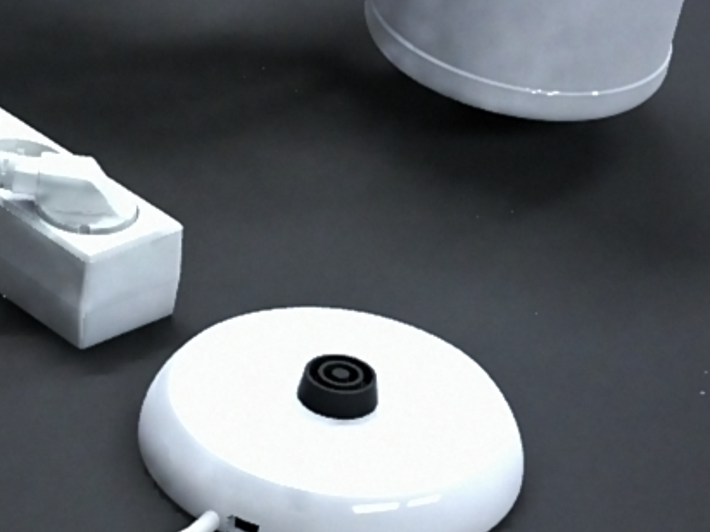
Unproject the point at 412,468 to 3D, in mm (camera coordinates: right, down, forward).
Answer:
(20, 70, 1026)

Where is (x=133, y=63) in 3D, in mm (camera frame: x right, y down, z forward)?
(-98, -90, 1314)

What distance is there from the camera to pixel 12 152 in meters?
1.161

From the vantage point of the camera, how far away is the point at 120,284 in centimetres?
110.4

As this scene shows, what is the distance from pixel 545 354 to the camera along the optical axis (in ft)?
3.762

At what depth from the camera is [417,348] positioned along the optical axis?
1.094 meters

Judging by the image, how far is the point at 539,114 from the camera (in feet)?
4.088

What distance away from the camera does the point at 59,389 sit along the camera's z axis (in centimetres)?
108.4

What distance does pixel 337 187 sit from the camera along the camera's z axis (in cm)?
124.0

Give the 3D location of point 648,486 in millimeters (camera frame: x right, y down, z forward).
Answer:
(106, 79, 1078)

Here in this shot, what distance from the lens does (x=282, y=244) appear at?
1194mm

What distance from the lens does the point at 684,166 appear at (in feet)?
4.242
